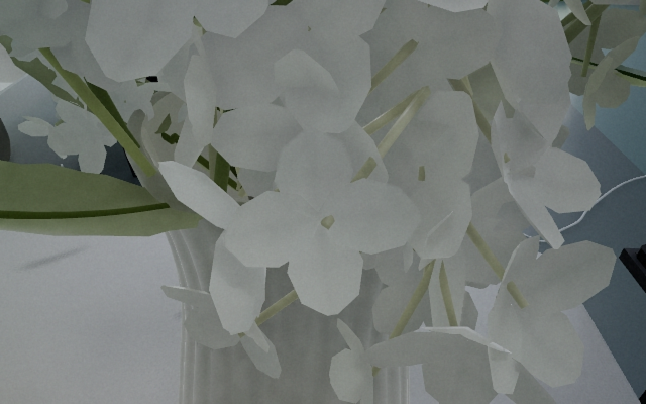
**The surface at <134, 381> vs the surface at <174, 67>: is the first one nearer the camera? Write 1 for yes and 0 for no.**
0

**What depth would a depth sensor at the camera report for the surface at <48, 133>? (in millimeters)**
104 mm

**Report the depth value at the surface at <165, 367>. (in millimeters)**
317 mm

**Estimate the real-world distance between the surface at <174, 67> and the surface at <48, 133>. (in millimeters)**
73 mm

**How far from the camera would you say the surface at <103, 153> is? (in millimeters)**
104 mm

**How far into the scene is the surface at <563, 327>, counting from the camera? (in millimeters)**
46 mm

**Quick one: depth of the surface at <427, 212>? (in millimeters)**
46 mm

